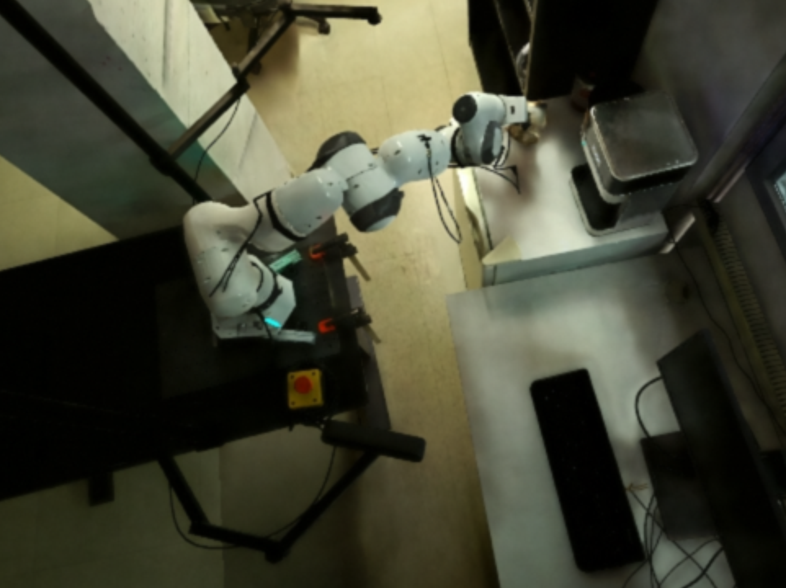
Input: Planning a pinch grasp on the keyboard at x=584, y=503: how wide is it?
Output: 0.16 m
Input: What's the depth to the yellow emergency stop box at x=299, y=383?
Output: 1.45 m
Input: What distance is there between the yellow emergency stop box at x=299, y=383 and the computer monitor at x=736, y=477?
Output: 0.93 m
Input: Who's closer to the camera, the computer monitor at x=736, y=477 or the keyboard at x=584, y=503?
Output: the computer monitor
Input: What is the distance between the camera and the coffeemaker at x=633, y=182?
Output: 1.40 m
